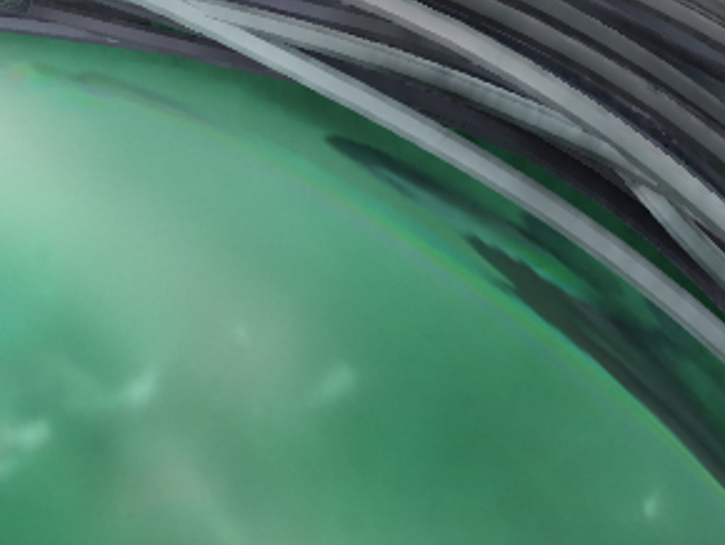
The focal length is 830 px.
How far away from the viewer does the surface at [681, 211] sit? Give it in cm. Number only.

11.7

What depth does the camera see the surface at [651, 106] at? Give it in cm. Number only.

12.1

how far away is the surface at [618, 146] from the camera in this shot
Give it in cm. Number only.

11.2

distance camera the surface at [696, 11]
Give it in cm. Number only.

13.5

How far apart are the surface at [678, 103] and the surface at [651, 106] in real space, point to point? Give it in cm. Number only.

0.8

